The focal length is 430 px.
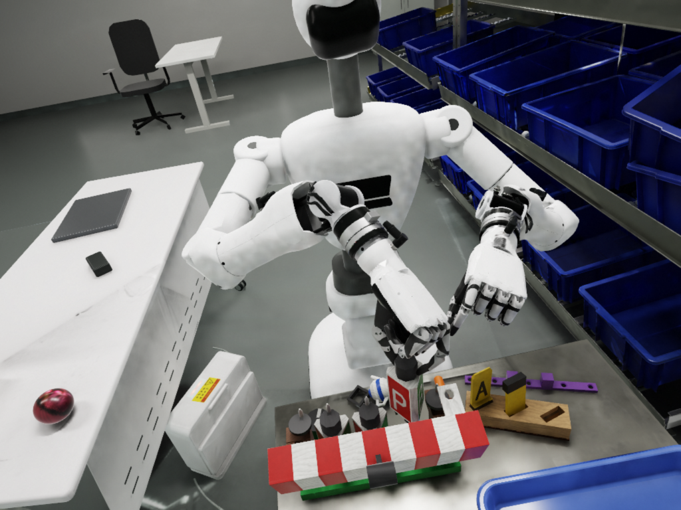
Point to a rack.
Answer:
(557, 422)

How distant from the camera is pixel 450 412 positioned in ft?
1.691

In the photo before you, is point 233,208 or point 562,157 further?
point 562,157

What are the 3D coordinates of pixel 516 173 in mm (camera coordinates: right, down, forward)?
(371, -172, 917)

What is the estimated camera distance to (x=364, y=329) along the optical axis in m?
1.249

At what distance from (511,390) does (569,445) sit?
0.401ft

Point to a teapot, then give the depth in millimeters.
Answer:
[374,392], 755 millimeters

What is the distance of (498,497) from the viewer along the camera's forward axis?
0.606 m

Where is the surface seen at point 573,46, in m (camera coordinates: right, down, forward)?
(1.040, -0.930, 1.941)

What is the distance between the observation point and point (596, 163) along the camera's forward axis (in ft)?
4.314

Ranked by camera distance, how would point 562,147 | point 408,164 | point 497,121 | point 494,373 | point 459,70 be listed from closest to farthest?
point 494,373, point 408,164, point 562,147, point 497,121, point 459,70

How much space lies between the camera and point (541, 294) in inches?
72.11

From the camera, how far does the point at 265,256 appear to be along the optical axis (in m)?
0.649

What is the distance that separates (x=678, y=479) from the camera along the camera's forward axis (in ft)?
1.980

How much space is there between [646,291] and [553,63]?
110.5 cm

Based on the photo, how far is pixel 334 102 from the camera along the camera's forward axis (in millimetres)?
895

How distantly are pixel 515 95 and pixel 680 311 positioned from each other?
3.196 ft

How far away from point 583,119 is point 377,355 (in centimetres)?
120.4

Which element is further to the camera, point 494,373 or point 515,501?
point 494,373
